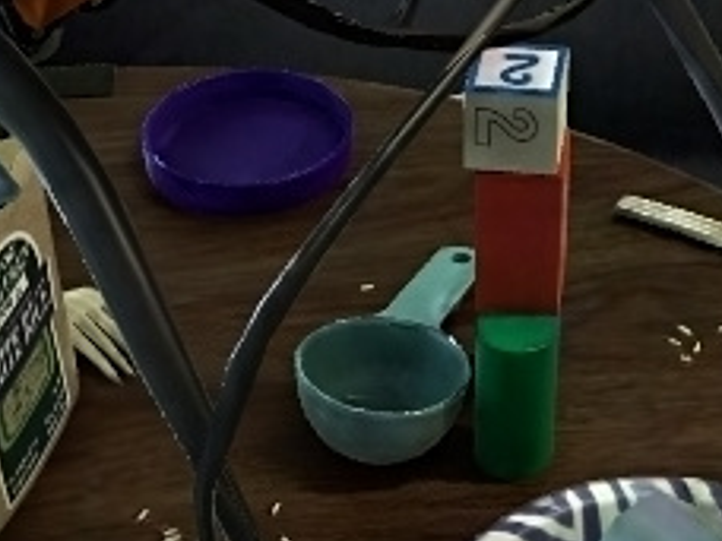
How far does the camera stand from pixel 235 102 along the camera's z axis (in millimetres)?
870

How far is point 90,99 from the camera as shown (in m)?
0.882

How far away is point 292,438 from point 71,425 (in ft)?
0.276

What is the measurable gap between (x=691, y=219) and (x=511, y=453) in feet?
0.558

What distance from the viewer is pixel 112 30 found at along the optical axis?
6.711 ft

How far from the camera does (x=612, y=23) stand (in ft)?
6.462

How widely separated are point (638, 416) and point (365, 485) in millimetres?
107

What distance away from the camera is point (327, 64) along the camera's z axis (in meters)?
2.040

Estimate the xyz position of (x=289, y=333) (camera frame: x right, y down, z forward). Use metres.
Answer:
(-0.028, 0.025, 0.740)

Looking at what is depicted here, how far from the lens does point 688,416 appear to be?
0.693m

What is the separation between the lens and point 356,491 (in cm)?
66.8

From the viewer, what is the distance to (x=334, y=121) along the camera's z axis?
33.64 inches

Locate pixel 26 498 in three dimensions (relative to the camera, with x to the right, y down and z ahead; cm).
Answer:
(-12.0, 8.2, 67.2)
